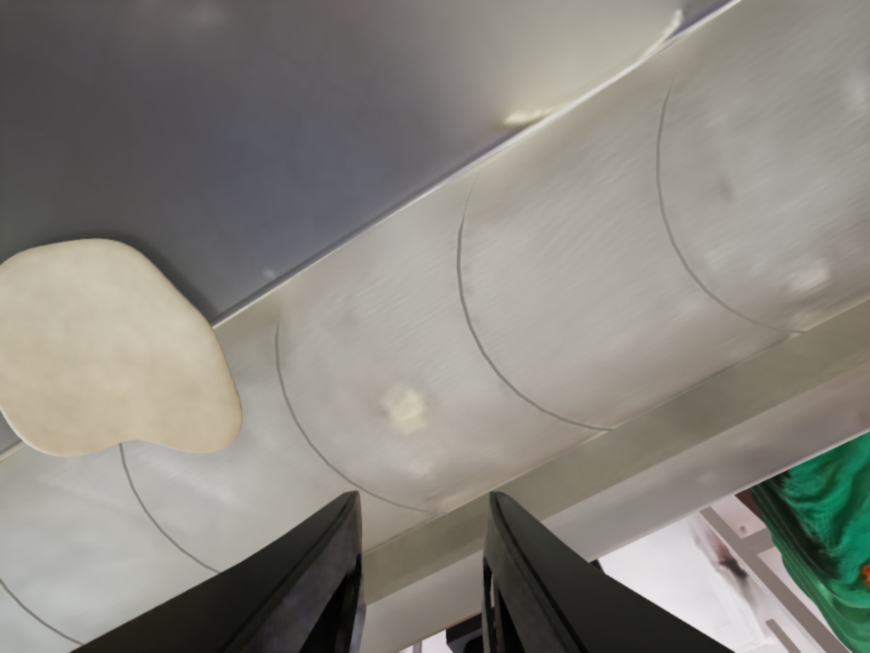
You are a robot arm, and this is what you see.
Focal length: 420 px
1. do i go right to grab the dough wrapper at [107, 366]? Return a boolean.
false
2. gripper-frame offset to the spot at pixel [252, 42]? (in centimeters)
left by 6.2 centimetres, up by 12.2 centimetres, forward by 9.6 centimetres
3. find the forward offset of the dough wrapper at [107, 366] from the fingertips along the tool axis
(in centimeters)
~9.2 centimetres
